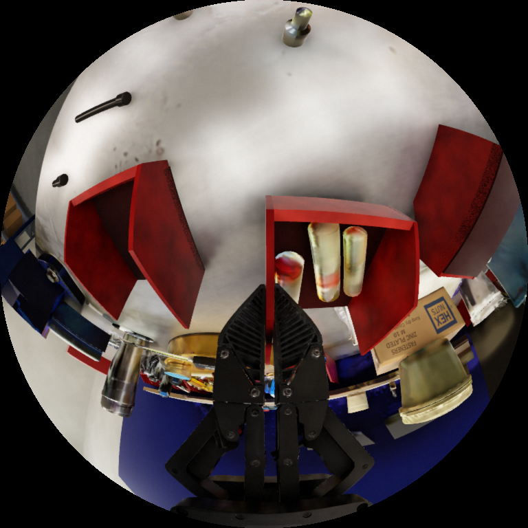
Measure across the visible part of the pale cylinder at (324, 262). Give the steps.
Physical span ≈ 2.0 cm
Endpoints: (312, 262), (340, 262)
Apparent span = 340 − 312 = 28 px
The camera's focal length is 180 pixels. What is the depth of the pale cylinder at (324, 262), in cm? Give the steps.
Depth = focal length × physical span / apparent span = 180 × 2.0 / 28 = 12.9 cm
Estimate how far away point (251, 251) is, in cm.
18.0
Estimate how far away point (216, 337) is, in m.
0.299
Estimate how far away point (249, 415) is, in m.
0.061
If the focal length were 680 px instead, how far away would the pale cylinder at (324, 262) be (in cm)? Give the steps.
Depth = focal length × physical span / apparent span = 680 × 2.0 / 28 = 48.6 cm
